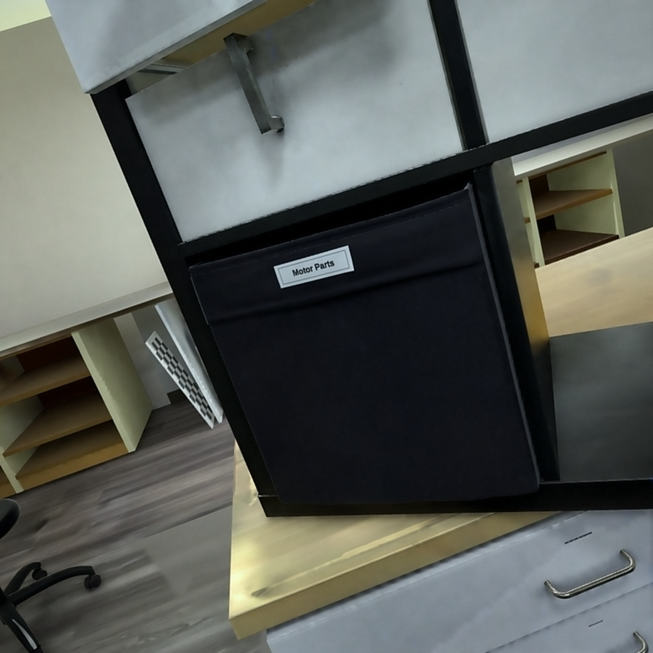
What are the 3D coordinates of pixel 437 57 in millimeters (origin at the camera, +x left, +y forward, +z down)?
(-95, 435, -229)

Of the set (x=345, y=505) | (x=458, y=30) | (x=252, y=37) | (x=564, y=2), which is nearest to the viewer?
(x=564, y=2)

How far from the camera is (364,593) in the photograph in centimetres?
59.1

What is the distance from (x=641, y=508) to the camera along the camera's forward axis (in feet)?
1.698

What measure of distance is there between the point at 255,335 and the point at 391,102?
0.279 meters

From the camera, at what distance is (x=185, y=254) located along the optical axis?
59.5 cm

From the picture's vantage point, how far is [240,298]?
0.564 m

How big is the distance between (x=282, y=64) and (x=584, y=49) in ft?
0.849

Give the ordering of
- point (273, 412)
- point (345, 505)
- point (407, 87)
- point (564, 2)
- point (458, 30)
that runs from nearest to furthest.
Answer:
point (564, 2)
point (458, 30)
point (407, 87)
point (273, 412)
point (345, 505)

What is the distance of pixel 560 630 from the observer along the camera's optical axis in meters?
0.644

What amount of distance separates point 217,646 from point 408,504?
138.5 cm

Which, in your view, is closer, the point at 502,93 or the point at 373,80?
the point at 502,93

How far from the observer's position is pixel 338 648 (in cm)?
58.9

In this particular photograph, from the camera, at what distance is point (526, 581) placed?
0.610m

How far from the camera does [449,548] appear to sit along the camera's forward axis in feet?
1.922

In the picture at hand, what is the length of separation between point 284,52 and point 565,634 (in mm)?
751

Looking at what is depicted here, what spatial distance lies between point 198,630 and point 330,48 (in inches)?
73.16

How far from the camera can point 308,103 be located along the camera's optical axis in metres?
0.487

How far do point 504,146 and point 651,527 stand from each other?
0.502 meters

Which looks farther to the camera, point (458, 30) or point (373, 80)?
point (373, 80)

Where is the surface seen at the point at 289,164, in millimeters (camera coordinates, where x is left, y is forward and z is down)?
(37, 516, -164)

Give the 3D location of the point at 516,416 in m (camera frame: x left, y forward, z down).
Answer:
(-0.188, 0.505, 0.089)

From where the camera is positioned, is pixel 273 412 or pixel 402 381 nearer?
pixel 402 381
